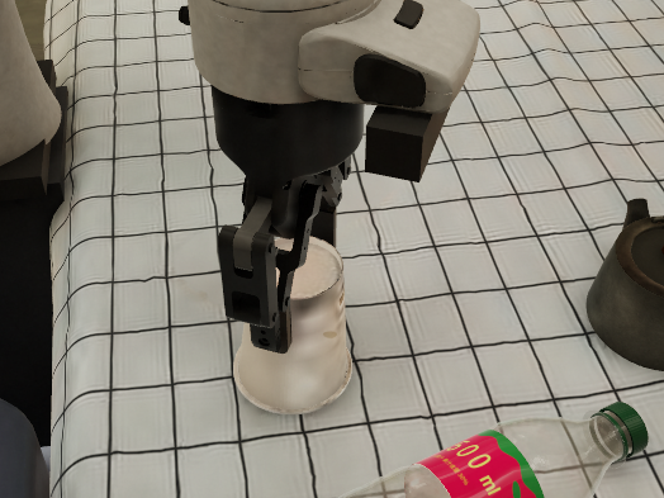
the surface at (x=71, y=369) depth:
60.4 cm
the surface at (x=55, y=412) vs the surface at (x=53, y=194) closest:
the surface at (x=55, y=412)
more distant of the surface at (x=401, y=257) / the surface at (x=232, y=95):
the surface at (x=401, y=257)
the surface at (x=518, y=255) distance from lens:
67.3 cm
estimated depth of the surface at (x=374, y=351):
60.8 cm
